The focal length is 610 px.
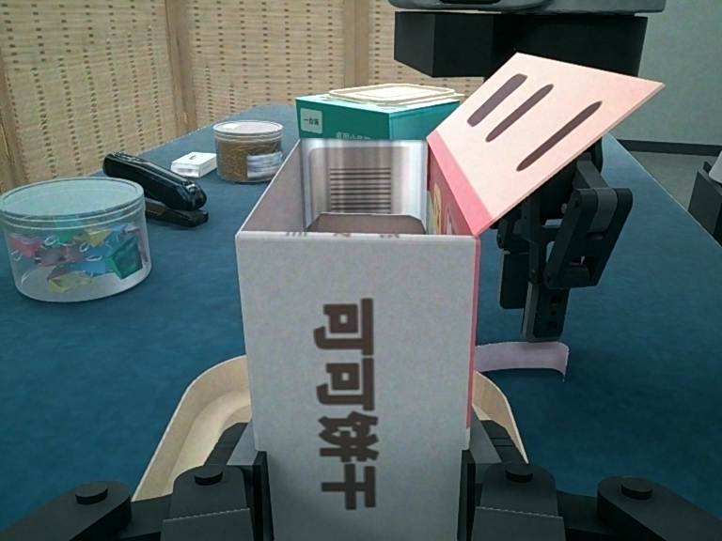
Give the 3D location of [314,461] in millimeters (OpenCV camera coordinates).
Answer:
(-9, 38, 122)

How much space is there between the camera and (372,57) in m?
1.59

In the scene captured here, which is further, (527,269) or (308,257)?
(527,269)

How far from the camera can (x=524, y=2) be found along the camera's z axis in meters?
0.26

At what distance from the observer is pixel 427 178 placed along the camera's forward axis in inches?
7.95

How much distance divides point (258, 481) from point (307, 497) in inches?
0.57

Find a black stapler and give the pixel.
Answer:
(186, 213)

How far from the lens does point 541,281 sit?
0.32 meters

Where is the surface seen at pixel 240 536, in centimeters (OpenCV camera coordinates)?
(-1.6, 3.6, 8.1)

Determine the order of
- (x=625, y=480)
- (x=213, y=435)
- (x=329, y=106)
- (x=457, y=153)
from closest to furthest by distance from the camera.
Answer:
(x=625, y=480)
(x=457, y=153)
(x=213, y=435)
(x=329, y=106)

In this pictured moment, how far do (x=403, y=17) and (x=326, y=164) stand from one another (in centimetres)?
14.7

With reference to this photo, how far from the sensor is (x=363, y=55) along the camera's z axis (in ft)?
5.20

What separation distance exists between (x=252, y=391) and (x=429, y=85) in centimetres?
160.5

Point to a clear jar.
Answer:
(264,166)

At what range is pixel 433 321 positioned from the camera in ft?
0.36

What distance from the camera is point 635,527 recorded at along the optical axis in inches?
3.66

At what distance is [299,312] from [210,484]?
0.110 feet

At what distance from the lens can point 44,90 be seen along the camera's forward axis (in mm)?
1250

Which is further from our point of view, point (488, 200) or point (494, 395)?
point (494, 395)

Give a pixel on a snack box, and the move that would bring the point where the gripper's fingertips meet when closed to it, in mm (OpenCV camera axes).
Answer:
[394,284], offset (5, -41, -40)
